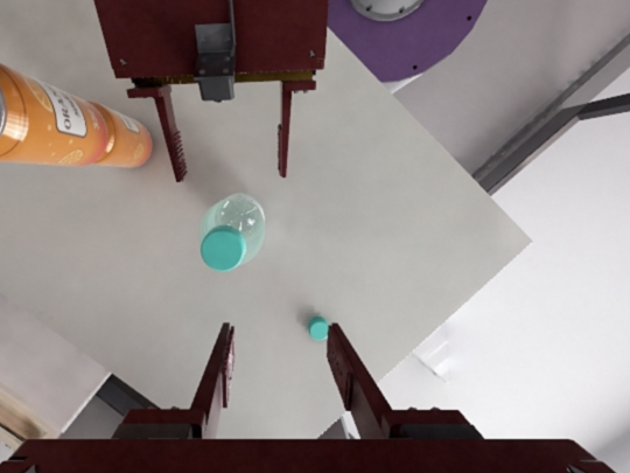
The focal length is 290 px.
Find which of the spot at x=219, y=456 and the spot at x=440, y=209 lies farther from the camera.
The spot at x=440, y=209.
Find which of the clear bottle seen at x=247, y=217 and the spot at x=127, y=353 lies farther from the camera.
The spot at x=127, y=353.
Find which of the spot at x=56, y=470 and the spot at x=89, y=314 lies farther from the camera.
The spot at x=89, y=314.
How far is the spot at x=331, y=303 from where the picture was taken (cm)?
46.8 centimeters.
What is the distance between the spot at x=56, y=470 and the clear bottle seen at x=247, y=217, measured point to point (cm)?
19.9 centimeters.
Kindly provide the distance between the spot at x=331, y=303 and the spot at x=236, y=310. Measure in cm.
15.1 centimeters.
